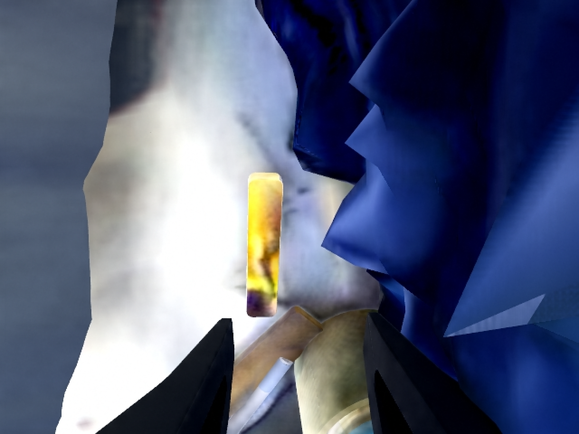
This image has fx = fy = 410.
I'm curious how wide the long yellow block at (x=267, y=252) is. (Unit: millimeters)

18

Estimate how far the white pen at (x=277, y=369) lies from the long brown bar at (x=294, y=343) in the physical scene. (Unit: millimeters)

21

